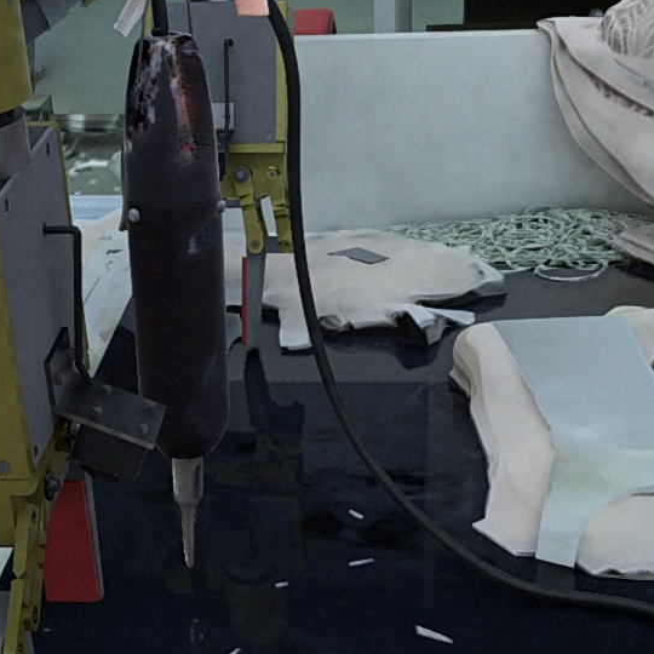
the pale fabric cutout located at (607, 437) observed depth (inches): 30.7
pixel (63, 607) observed depth (inches): 26.6
pixel (170, 489) observed depth (inches): 30.4
pixel (118, 385) observed depth (inches): 35.0
